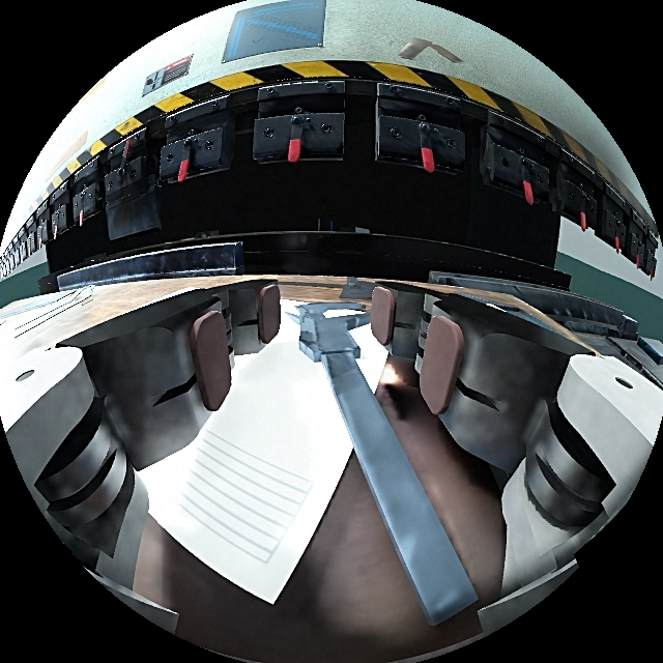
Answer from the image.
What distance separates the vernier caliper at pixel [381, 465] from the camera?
The distance between the lens and the vernier caliper at pixel [381, 465] is 7.2 centimeters.
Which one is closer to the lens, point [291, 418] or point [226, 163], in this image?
Point [291, 418] and point [226, 163] differ in depth, and the closer of them is point [291, 418].
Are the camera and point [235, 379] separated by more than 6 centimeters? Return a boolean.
true
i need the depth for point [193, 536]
Point [193, 536] appears at a camera distance of 4.5 centimeters.
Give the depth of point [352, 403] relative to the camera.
Relative to the camera, point [352, 403] sits at a depth of 10.2 centimeters.
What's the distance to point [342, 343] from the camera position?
From the lens, point [342, 343] is about 15.0 centimeters away.
